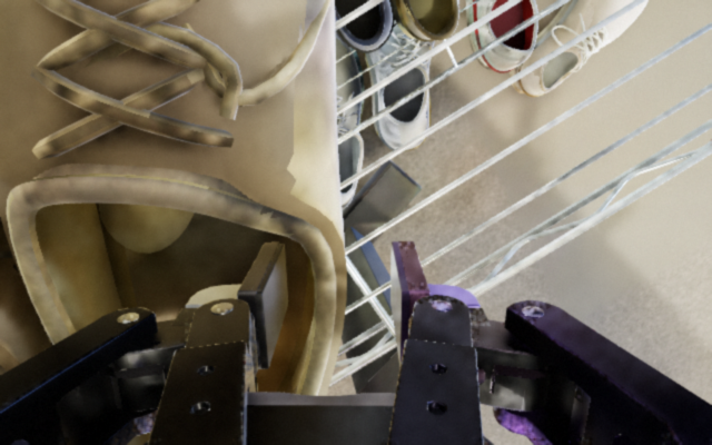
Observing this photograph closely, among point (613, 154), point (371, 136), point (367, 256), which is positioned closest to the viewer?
point (367, 256)

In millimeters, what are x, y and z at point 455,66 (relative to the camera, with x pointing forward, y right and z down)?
(639, 138, -217)

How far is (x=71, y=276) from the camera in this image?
0.141 metres

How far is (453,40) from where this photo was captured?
20.0 centimetres

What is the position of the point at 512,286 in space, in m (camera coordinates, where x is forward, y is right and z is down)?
(0.976, 0.332, 0.136)

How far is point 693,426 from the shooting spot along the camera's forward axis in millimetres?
66

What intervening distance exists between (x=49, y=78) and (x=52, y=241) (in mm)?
59

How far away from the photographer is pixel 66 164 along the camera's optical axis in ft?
0.316

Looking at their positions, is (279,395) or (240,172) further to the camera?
(240,172)

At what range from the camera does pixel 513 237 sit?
93.4cm

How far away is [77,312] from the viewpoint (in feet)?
0.467

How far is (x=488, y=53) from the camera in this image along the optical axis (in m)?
0.741

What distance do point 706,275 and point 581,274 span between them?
339 millimetres

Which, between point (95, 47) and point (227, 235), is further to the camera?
point (227, 235)

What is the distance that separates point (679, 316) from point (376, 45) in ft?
3.414

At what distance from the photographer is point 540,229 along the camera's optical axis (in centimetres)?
26.6

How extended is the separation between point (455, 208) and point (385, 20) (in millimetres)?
449
